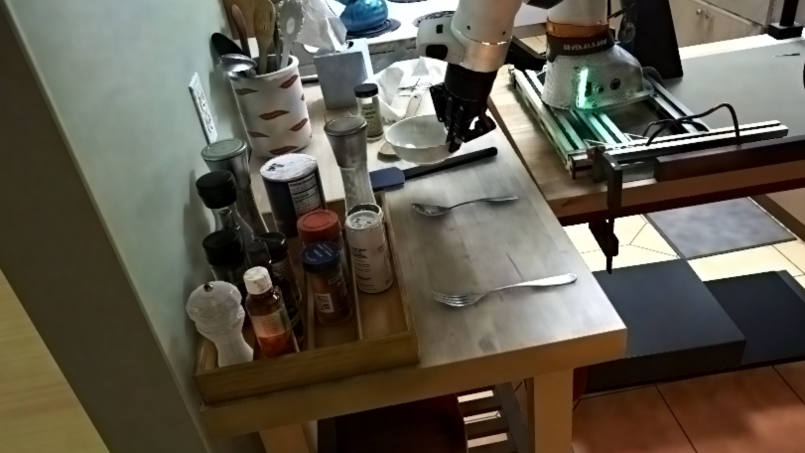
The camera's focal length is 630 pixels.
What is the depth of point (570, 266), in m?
0.906
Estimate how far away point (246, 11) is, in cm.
137.5
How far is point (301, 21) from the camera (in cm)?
131.1
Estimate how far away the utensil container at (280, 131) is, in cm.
129.9
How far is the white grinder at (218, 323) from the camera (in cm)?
69.6
